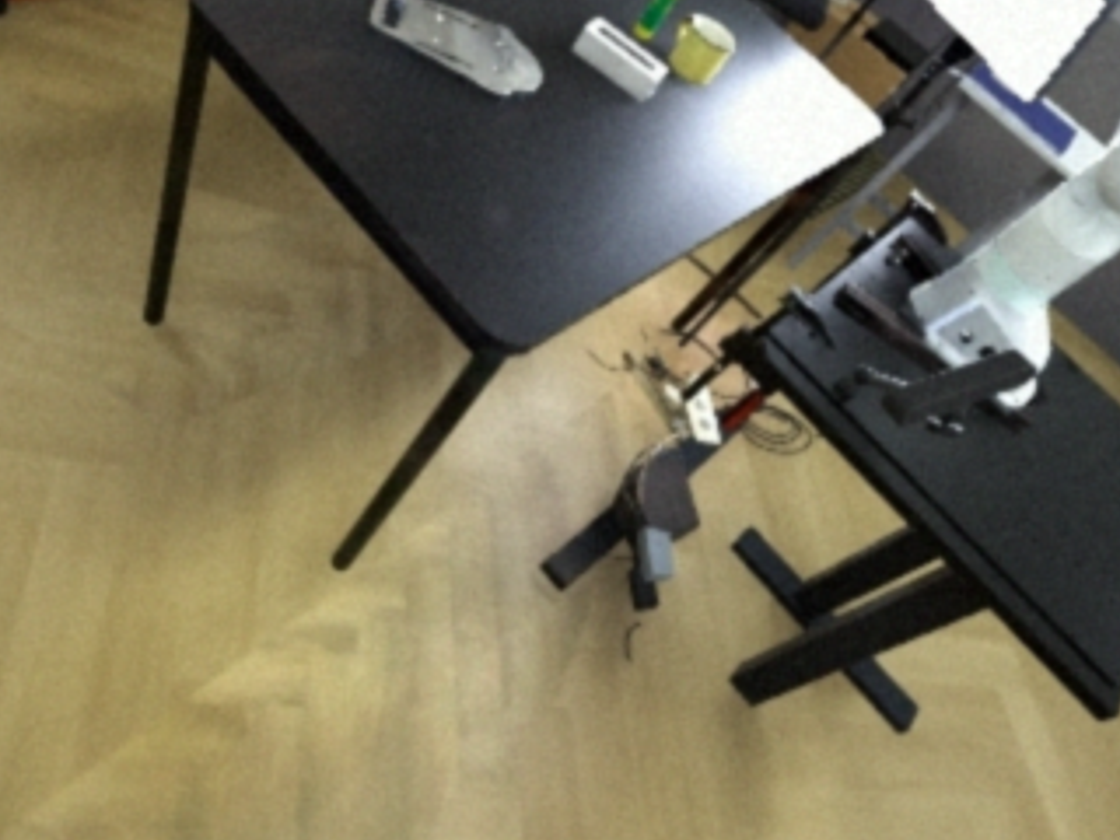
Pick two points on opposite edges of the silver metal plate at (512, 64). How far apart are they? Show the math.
Actual span ~ 27.5 cm
Edges: (375, 2), (538, 84)
Span in pixels = sqrt((538 - 375)**2 + (84 - 2)**2) = 182 px
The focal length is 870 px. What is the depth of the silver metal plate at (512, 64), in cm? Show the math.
Distance from the camera = focal length * actual span / span in pixels = 870 * 27.5 / 182 = 131.5 cm
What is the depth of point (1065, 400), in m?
1.376
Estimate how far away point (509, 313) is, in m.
1.068
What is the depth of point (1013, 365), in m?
0.909
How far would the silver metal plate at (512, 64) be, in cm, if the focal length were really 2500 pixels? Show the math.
Distance from the camera = focal length * actual span / span in pixels = 2500 * 27.5 / 182 = 377.7 cm
